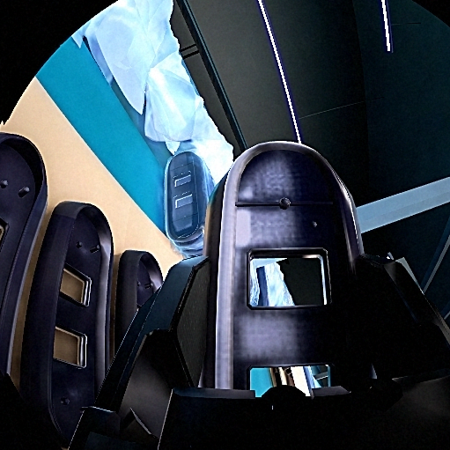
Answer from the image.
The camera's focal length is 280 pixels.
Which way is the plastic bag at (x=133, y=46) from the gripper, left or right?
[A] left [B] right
[A]
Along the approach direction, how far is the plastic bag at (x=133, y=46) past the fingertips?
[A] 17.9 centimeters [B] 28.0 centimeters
[B]
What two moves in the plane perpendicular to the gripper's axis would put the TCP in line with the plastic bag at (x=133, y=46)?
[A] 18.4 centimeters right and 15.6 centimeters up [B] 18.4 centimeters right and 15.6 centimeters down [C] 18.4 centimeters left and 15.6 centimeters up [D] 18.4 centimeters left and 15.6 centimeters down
[C]
